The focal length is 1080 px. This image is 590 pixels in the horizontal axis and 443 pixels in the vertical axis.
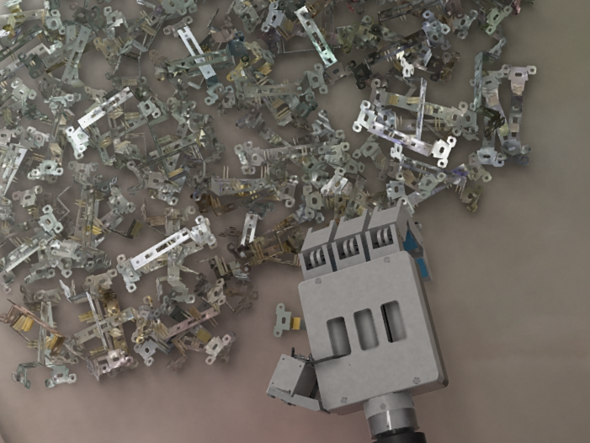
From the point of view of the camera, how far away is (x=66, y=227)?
3.794ft

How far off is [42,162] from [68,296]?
0.505 ft

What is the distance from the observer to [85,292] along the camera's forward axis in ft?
3.61

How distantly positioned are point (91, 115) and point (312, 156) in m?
0.24

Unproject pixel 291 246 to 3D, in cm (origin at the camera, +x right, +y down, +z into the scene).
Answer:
(-0.3, 2.4, 106.5)

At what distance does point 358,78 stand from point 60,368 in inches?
16.84

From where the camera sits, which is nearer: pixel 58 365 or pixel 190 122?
pixel 58 365

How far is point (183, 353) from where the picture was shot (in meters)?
1.08

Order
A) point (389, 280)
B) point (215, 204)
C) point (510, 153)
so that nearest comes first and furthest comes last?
point (389, 280), point (510, 153), point (215, 204)

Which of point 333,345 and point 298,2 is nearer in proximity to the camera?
point 333,345

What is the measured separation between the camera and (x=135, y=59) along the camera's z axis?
1180 millimetres

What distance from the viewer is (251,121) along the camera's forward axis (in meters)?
1.12

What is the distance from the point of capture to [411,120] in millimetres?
1116

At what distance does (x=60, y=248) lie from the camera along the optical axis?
110.9cm

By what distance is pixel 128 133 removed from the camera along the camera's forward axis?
114.3 centimetres

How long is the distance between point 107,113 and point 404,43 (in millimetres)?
329

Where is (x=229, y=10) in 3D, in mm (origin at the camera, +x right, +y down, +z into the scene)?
(-71, -228, 1168)
